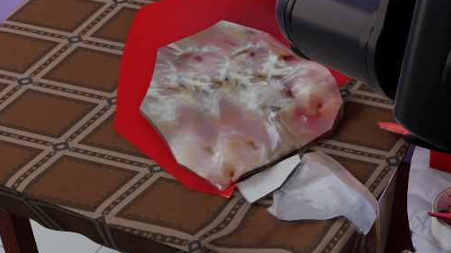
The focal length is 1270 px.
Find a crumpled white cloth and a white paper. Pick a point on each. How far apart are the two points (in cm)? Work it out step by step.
Crumpled white cloth: pixel (326, 194), depth ~ 170.5 cm
White paper: pixel (269, 183), depth ~ 173.6 cm
Difference across the image ~ 7.7 cm
Depth difference = 173.6 - 170.5 = 3.1 cm
Total distance = sqrt(difference across the image**2 + depth difference**2) = sqrt(7.7**2 + 3.1**2) = 8.3 cm
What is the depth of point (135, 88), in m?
1.899
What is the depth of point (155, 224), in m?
1.701
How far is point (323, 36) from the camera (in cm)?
112.1
